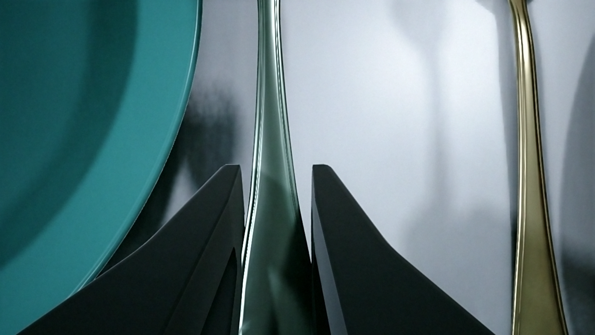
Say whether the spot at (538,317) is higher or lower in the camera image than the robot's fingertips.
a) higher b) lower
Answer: b
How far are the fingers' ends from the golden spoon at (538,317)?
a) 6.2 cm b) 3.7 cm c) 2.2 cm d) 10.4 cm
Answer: d
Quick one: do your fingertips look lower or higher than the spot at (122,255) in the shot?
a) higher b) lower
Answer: a
